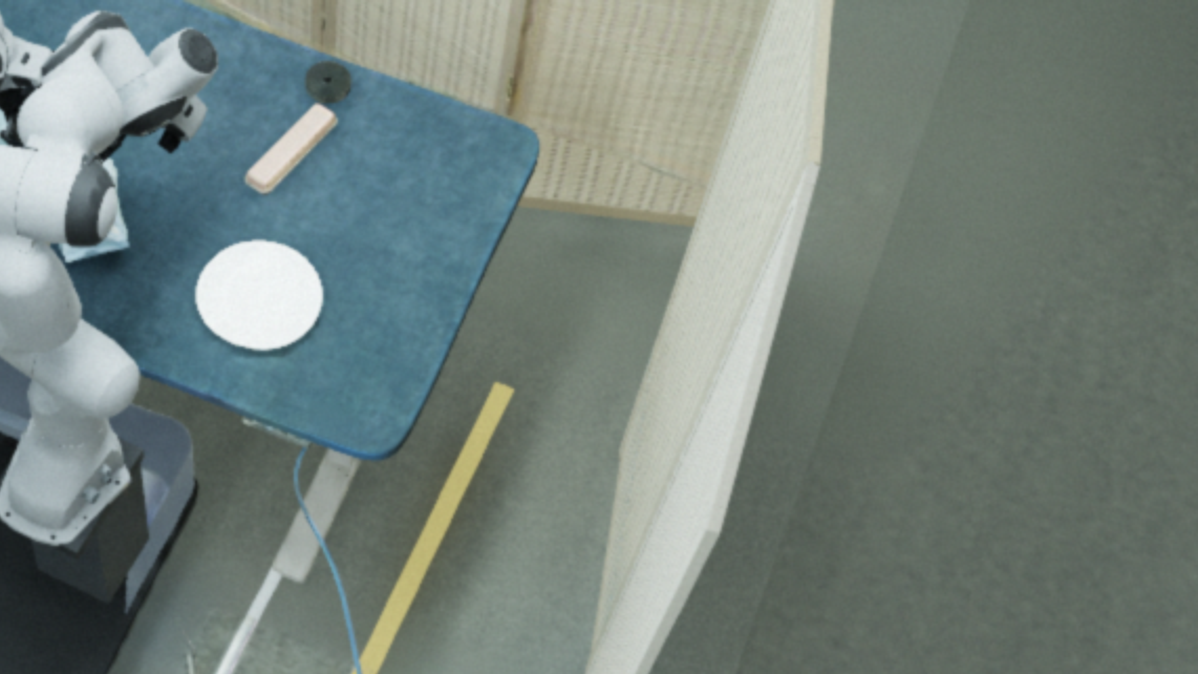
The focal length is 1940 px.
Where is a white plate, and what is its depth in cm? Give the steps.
Position in the image: (271, 274)
Endpoints: (195, 295), (323, 295)
Apparent size = 323 − 195 = 128 px
Real size ≈ 21.0 cm
Distance = focal length × real size / apparent size = 1940 × 21.0 / 128 = 318.3 cm
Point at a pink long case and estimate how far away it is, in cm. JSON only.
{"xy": [267, 166], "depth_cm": 330.4}
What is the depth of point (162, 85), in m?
2.769
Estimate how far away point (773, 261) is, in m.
2.331
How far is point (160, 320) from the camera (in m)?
3.188
